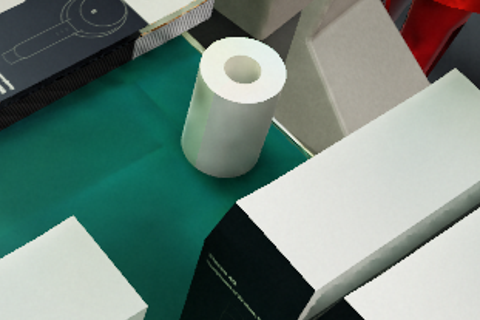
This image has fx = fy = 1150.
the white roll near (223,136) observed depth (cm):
113.4
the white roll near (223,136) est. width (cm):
8.2
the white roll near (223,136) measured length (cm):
14.4
